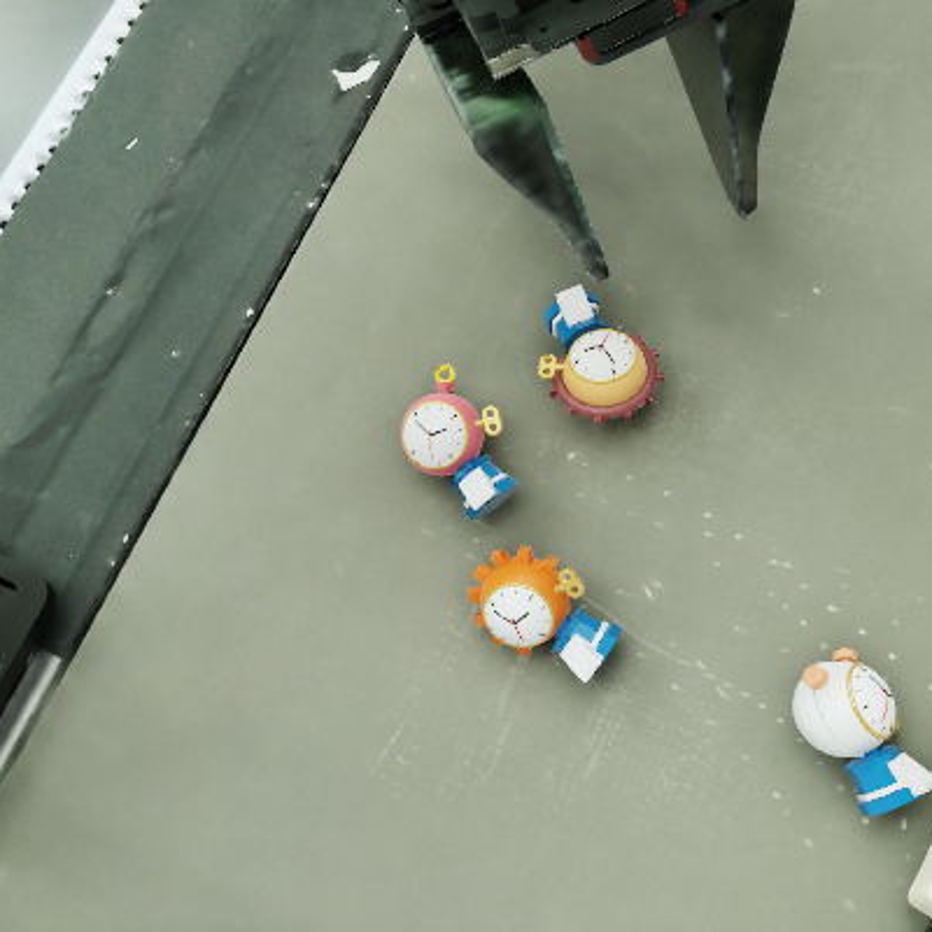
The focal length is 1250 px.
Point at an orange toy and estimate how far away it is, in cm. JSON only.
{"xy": [539, 609], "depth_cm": 40.6}
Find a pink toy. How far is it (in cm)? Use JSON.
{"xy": [457, 439], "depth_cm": 43.4}
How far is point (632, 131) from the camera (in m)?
0.50
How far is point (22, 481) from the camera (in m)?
0.48
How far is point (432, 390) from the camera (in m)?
0.47
